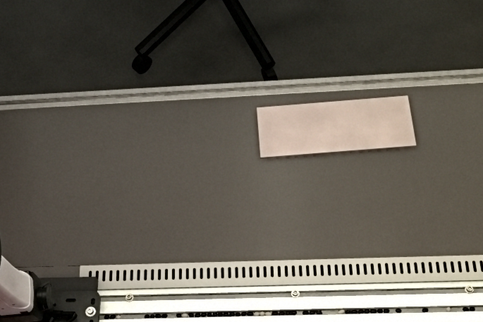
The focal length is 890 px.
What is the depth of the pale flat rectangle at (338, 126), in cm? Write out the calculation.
Actual size ≈ 25.9 cm
Edge pixels: (258, 133), (412, 121)
Size in the image = √((412 - 258)² + (133 - 121)²) = 154 px
Distance = focal length × actual size / size in the image = 890 × 25.9 / 154 = 149.7 cm
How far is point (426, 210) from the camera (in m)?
1.427
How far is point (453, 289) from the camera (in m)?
1.365
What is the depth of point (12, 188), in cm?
150.9
